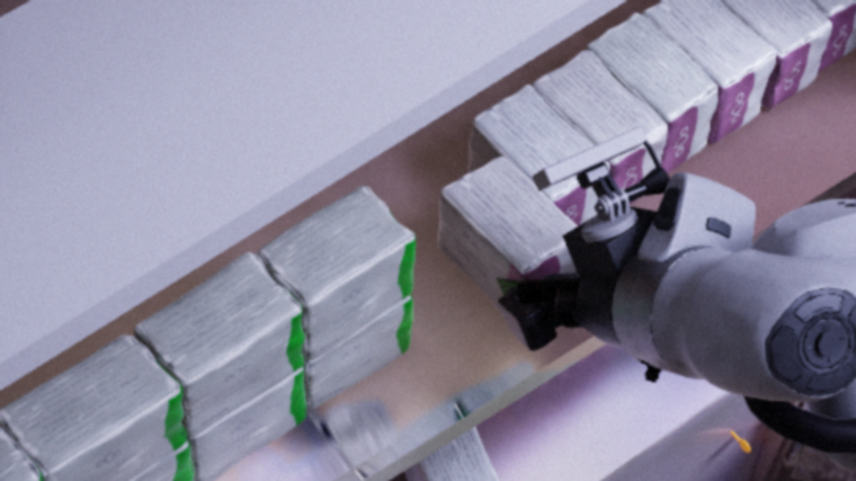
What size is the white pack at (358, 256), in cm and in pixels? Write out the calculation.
Physical size ≈ 9.2 cm
Endpoints: (294, 299), (402, 227)
Apparent size = √((402 - 294)² + (299 - 227)²) = 130 px
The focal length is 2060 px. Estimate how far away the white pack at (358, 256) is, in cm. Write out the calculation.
Distance = focal length × physical size / apparent size = 2060 × 9.2 / 130 = 145.8 cm
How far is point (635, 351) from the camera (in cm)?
137.7
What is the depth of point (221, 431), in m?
1.433
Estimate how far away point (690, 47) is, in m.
1.622
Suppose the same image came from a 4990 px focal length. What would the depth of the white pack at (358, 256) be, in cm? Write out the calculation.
Distance = focal length × physical size / apparent size = 4990 × 9.2 / 130 = 353.1 cm
